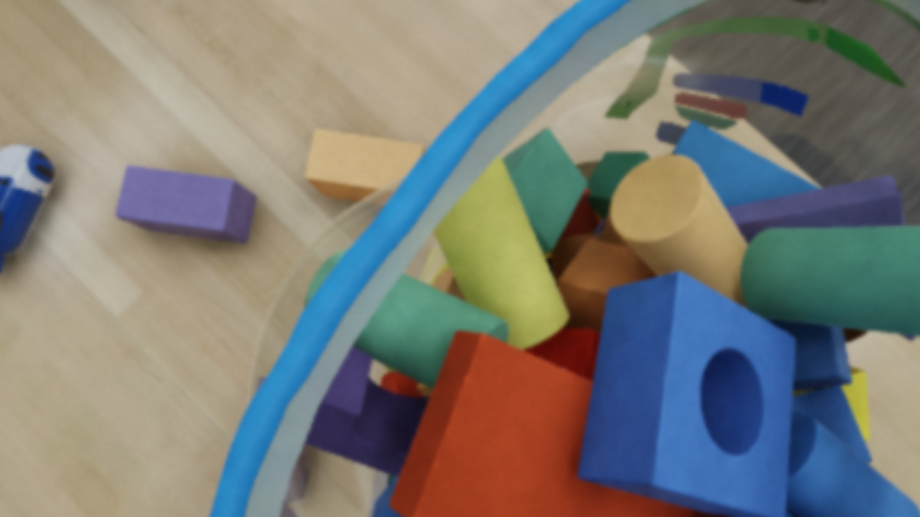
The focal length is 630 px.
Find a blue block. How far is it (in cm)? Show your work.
Location: (682, 410)
Edges: (679, 505), (715, 291)
Size in the image = √((715 - 679)² + (505 - 291)²) = 217 px
True size ≈ 7.7 cm
Distance = focal length × true size / size in the image = 630 × 7.7 / 217 = 22.4 cm
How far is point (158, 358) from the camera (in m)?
0.448
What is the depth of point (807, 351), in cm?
27.8
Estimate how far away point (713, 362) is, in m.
0.249
